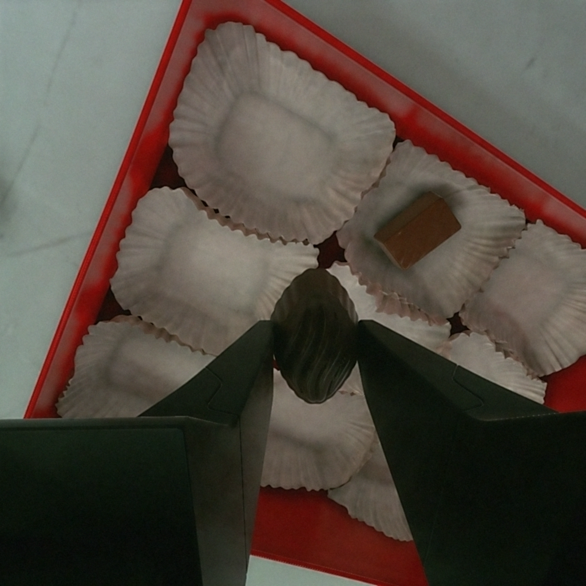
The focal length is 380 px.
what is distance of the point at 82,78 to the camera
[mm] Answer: 160 millimetres
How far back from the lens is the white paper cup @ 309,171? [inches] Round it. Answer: 7 inches
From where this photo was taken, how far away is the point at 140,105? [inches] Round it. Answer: 7 inches
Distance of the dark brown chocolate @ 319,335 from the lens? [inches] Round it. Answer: 4 inches
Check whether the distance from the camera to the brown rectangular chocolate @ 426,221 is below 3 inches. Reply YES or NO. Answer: NO
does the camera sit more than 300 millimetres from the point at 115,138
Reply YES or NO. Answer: NO
